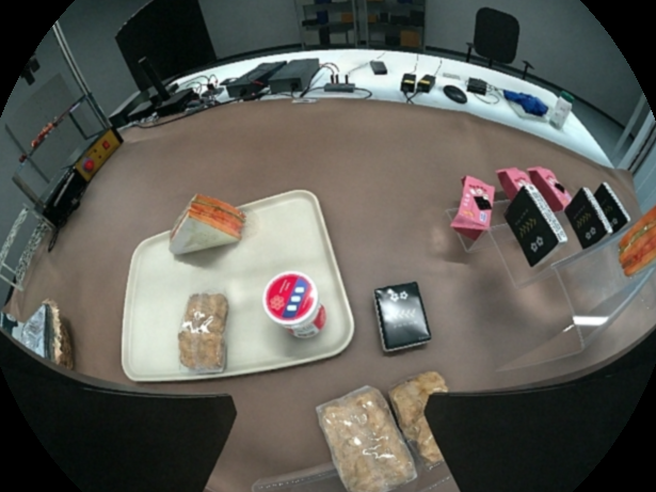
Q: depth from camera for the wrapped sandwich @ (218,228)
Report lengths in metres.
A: The wrapped sandwich @ (218,228) sits 0.313 m from the camera.
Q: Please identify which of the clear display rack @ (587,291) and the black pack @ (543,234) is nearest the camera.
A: Measured from the camera, the closer of the clear display rack @ (587,291) and the black pack @ (543,234) is the clear display rack.
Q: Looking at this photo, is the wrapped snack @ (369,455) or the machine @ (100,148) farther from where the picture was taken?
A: For the wrapped snack @ (369,455) versus the machine @ (100,148), the deeper object is the machine.
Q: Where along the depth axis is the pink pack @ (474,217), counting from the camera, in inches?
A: The estimated depth of the pink pack @ (474,217) from the camera is 10.6 in.
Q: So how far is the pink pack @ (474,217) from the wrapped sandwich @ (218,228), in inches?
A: From the pink pack @ (474,217) to the wrapped sandwich @ (218,228) it is 13.5 in.
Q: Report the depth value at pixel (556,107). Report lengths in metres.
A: From the lens, pixel (556,107) is about 0.462 m away.
